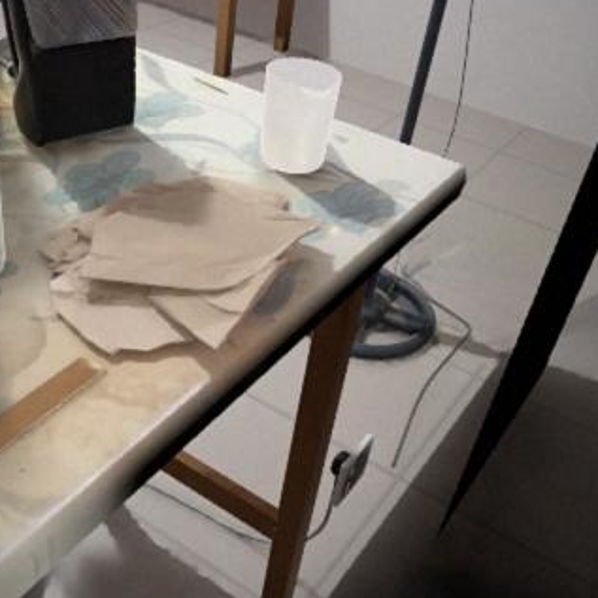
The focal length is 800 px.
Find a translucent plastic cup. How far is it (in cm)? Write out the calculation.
Position in the image: (289, 91)
Endpoints: (293, 173), (305, 58)
Span in pixels = √((305 - 293)² + (173 - 58)²) = 116 px
Actual span ≈ 11.9 cm
Depth = focal length × actual span / span in pixels = 800 × 11.9 / 116 = 82.1 cm
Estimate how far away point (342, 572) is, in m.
1.41
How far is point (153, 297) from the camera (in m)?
0.62
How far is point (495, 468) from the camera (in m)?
1.64
